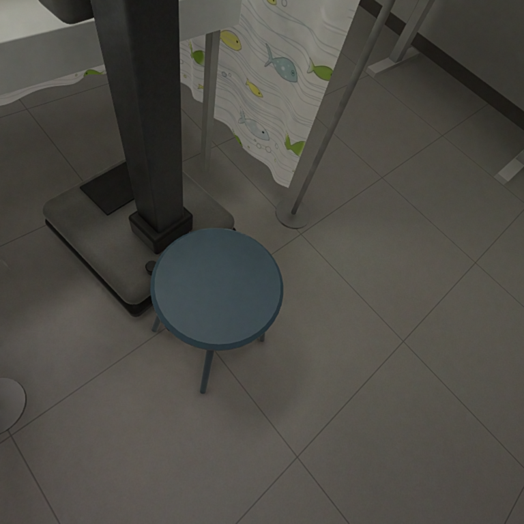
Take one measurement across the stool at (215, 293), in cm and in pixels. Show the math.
Real size ≈ 31.2 cm
Edge pixels: (171, 333), (266, 249)
Apparent size = √((266 − 171)² + (333 − 249)²) = 127 px
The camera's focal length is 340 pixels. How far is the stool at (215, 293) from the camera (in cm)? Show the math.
Depth = focal length × real size ÷ apparent size = 340 × 31.2 ÷ 127 = 83.5 cm
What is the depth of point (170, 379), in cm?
113.2
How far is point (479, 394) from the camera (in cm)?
131.1
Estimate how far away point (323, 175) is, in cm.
168.8
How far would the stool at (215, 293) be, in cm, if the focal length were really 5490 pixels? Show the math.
Depth = focal length × real size ÷ apparent size = 5490 × 31.2 ÷ 127 = 1348.7 cm
